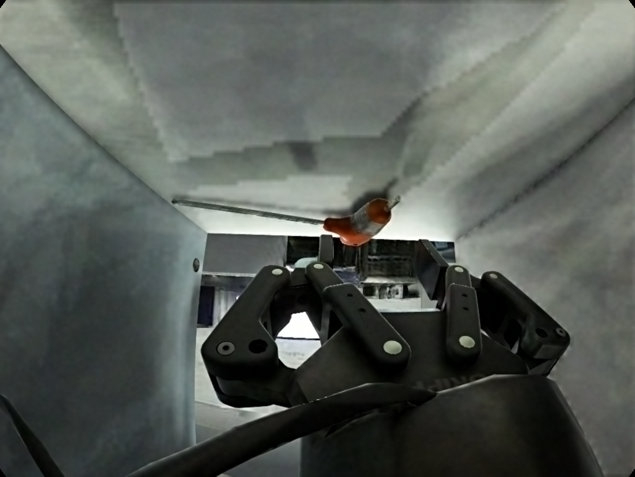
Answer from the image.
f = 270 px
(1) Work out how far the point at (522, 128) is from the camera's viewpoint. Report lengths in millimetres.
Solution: 98 mm
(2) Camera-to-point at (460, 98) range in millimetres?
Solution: 91 mm
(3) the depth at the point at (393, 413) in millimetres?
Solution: 40 mm
